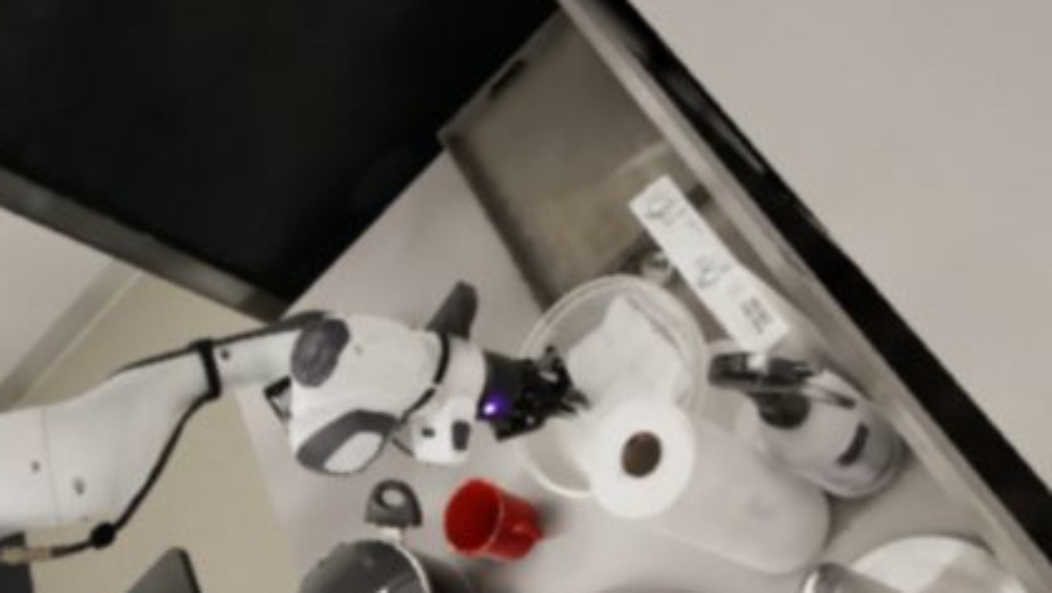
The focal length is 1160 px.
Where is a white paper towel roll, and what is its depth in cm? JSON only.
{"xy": [691, 471], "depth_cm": 96.4}
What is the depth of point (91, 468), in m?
1.03
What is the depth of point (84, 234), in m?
1.63
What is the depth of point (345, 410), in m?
1.10
